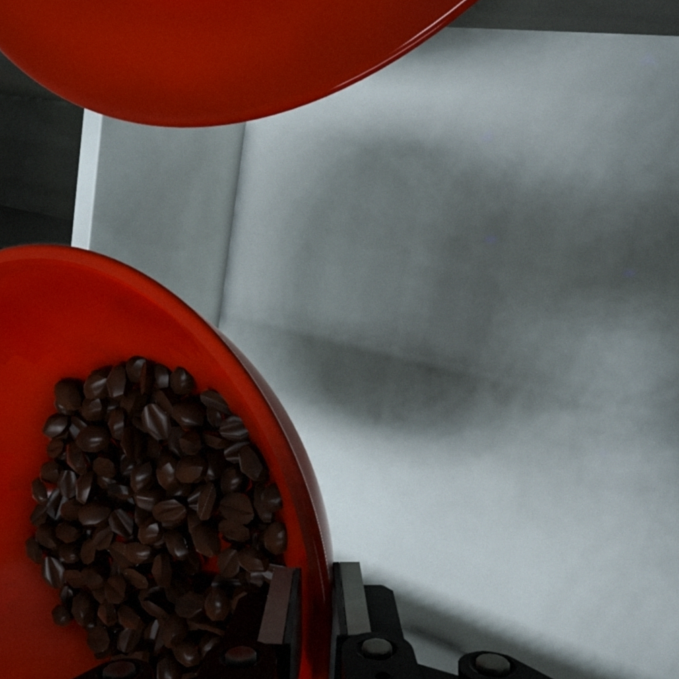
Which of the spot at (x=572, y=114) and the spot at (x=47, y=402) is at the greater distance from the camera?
That's the spot at (x=572, y=114).
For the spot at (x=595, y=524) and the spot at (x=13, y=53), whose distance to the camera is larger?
The spot at (x=595, y=524) is further away.
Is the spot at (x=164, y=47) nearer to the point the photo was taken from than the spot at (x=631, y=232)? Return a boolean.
true
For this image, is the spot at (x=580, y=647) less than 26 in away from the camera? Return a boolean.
true
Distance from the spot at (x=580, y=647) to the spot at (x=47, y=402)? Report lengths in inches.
It comes to 11.7 in.
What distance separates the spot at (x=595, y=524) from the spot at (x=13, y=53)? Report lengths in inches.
12.8 in
